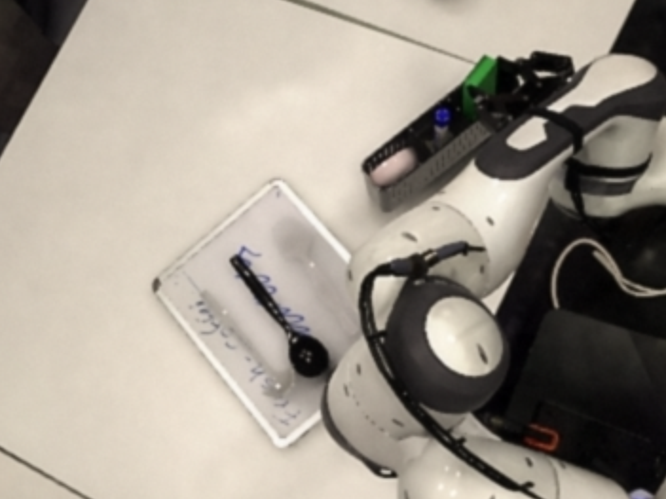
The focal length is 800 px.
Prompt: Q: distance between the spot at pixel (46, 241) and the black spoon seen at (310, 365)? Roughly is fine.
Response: approx 0.5 m

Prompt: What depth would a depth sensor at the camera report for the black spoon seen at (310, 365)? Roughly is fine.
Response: Estimated at 1.2 m.

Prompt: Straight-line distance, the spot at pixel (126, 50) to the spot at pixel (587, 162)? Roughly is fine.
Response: 0.9 m

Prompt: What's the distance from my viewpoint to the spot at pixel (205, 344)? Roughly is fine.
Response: Depth: 1.3 m.

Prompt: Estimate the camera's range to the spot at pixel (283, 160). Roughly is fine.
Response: Somewhere near 1.4 m.

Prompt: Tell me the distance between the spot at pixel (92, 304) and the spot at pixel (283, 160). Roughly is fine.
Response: I get 0.4 m.

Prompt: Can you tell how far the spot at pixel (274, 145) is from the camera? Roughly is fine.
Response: Its depth is about 1.4 m.

